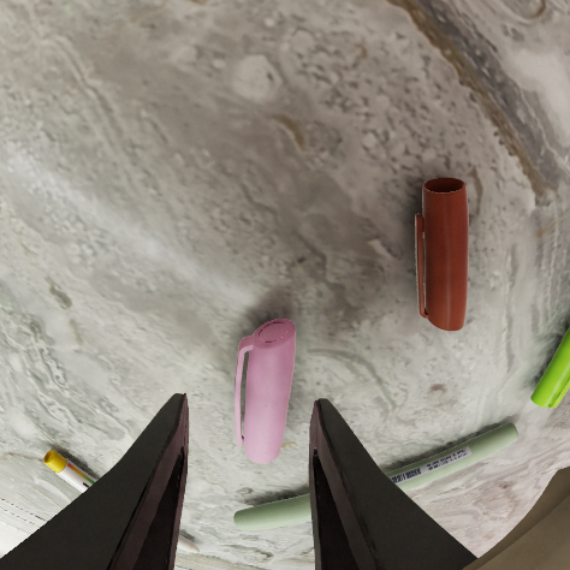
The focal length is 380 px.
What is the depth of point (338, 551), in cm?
6.9
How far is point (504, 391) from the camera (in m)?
0.122
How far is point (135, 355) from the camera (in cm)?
11.3
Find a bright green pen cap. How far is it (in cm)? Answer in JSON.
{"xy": [564, 370], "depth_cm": 10.3}
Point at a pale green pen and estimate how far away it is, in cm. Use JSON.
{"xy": [421, 474], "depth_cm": 13.2}
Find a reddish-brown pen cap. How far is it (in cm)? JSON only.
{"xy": [444, 314], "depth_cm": 8.9}
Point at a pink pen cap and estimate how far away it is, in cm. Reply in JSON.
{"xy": [261, 421], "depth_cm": 10.6}
